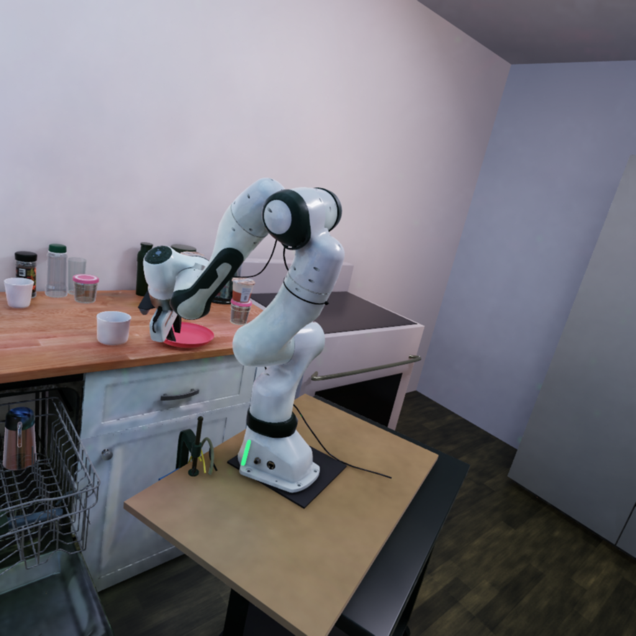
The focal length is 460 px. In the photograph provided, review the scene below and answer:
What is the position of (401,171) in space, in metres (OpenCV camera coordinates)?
(0.501, -0.877, 2.733)

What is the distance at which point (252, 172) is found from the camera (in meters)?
2.095

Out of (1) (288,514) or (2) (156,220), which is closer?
(1) (288,514)

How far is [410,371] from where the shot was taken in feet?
7.780

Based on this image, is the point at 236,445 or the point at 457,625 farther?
the point at 457,625

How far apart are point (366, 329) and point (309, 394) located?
395 millimetres

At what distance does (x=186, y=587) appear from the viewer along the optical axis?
1.679 meters

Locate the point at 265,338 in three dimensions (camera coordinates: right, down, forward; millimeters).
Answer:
(-120, 46, 1039)

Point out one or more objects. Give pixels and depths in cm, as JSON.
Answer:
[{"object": "clear bottle", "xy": [54, 261], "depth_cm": 162.7}, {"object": "jar", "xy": [86, 295], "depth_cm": 165.9}, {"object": "white container", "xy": [118, 326], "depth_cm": 137.1}]

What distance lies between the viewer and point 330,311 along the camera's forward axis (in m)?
2.201

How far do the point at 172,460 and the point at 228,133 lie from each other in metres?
1.347

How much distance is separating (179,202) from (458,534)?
6.659 feet

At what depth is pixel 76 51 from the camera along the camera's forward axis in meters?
1.517

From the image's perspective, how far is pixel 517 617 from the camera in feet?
6.047

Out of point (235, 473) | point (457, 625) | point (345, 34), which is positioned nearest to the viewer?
point (235, 473)

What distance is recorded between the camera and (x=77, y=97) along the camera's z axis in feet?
5.130

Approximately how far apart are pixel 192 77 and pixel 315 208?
120.2cm

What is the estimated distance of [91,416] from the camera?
1.332 m
